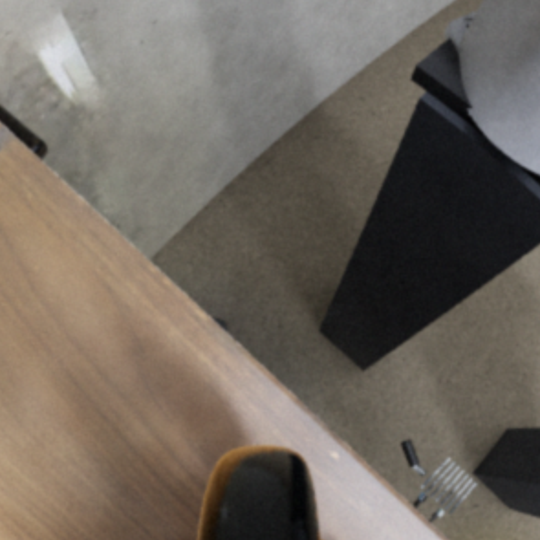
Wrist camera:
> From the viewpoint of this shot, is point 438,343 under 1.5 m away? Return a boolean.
true
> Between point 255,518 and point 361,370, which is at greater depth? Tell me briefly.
The farther one is point 361,370.
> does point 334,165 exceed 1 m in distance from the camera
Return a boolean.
true
